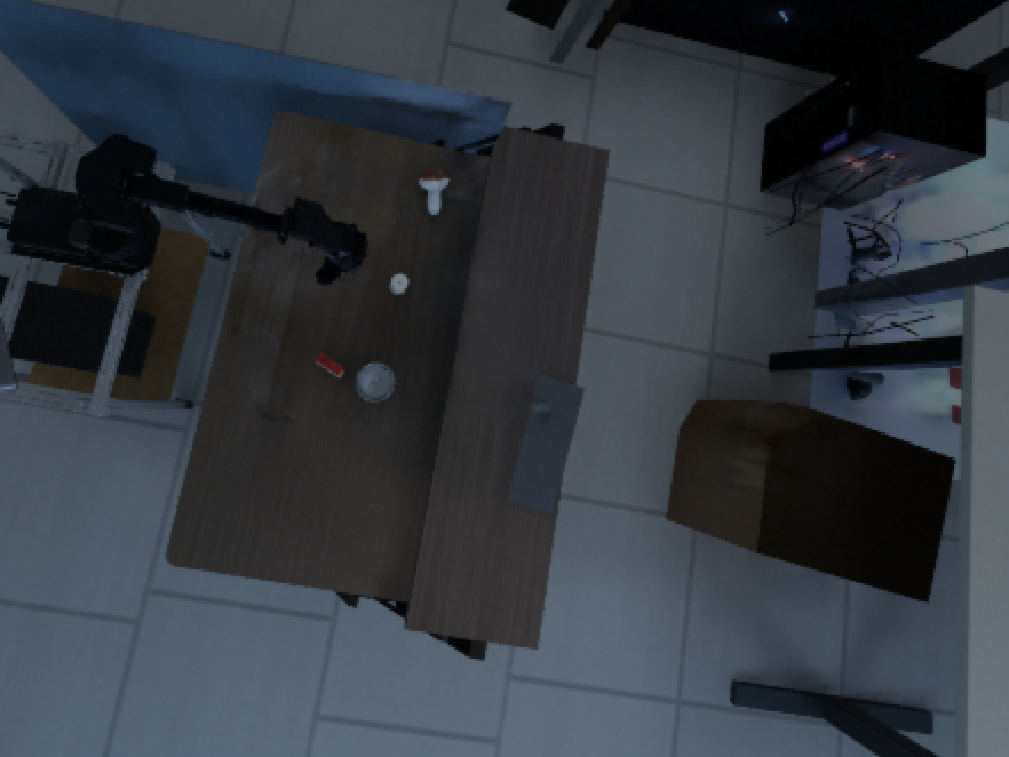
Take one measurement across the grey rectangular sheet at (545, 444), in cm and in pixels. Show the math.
Physical size ≈ 19.9 cm
Edge pixels: (529, 507), (563, 382)
Size in the image = √((563 - 529)² + (507 - 382)²) = 130 px
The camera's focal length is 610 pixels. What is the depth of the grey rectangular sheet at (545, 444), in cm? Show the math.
Depth = focal length × physical size / size in the image = 610 × 19.9 / 130 = 93.4 cm
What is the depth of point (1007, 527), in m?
1.15
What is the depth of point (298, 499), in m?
1.01
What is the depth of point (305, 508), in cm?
101.2
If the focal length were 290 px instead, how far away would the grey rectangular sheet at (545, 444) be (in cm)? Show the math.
Depth = focal length × physical size / size in the image = 290 × 19.9 / 130 = 44.4 cm
